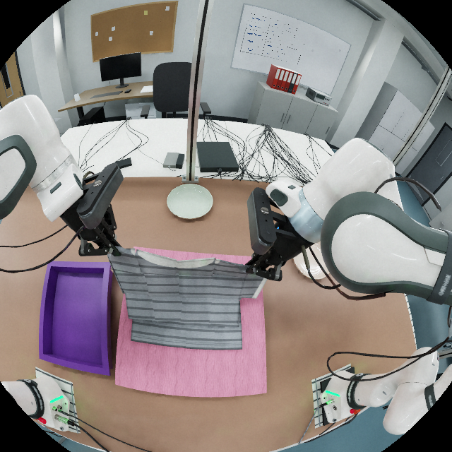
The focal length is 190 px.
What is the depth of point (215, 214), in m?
0.802
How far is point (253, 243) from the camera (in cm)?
27.6
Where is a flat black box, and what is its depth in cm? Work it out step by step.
Location: (227, 159)
Opposite edges: (197, 156), (235, 156)
Apparent size = 235 - 197 = 38 px
Actual size ~ 20.9 cm
Depth = focal length * actual size / apparent size = 190 * 20.9 / 38 = 104.5 cm
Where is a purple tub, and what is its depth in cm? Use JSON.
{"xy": [85, 314], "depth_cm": 47.4}
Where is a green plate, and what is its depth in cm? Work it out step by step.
Location: (198, 203)
Opposite edges: (166, 201), (212, 201)
Apparent size = 212 - 166 = 46 px
Actual size ~ 20.1 cm
Depth = focal length * actual size / apparent size = 190 * 20.1 / 46 = 83.0 cm
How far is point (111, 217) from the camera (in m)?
0.348
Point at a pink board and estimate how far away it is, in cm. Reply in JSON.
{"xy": [220, 370], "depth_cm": 40.7}
